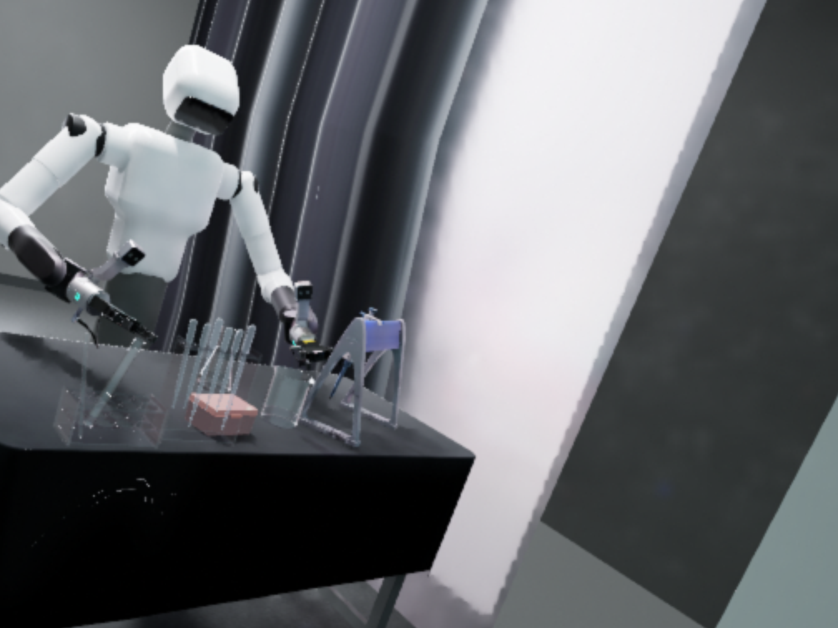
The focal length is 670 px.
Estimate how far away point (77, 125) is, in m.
1.630
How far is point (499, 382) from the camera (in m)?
2.120
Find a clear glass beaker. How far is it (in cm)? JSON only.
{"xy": [285, 381], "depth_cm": 143.4}
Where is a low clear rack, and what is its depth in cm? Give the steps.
Location: (132, 437)
Opposite edges: (56, 415), (164, 423)
Apparent span = √((164 - 56)² + (423 - 415)²) = 108 px
True span ≈ 17.2 cm
Distance from the camera = focal length × true span / apparent span = 670 × 17.2 / 108 = 106.7 cm
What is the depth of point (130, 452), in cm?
110.4
